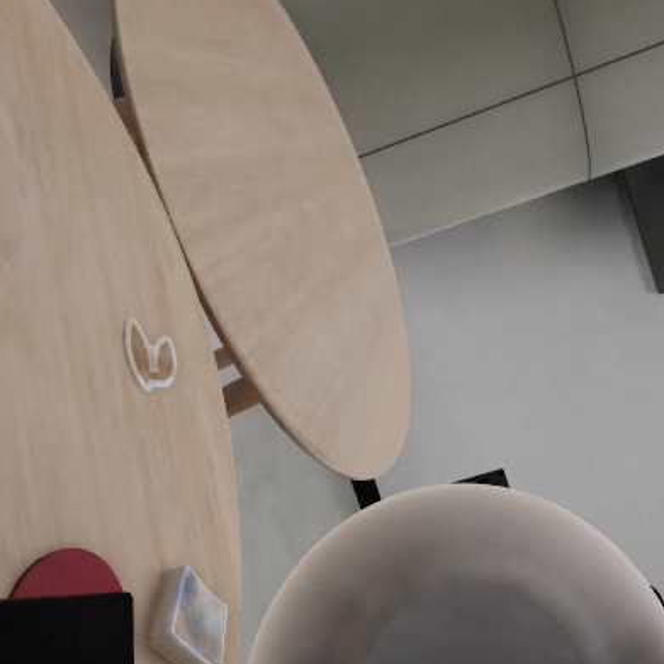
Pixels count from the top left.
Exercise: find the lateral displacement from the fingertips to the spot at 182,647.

163 mm to the left

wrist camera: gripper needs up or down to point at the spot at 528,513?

up

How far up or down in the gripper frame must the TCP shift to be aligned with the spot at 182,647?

169 mm down

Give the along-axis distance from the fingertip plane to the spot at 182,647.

319 mm

